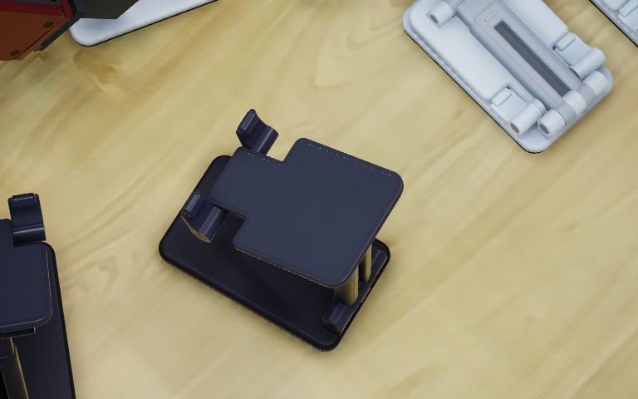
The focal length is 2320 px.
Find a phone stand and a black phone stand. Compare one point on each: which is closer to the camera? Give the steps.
Phone stand: pixel (537, 78), depth ≈ 126.3 cm
Black phone stand: pixel (327, 225), depth ≈ 113.8 cm
Comparison: 113.8 < 126.3
Closer: black phone stand
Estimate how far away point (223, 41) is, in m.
1.293
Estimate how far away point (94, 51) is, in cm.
129.0
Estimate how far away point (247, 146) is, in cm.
117.8
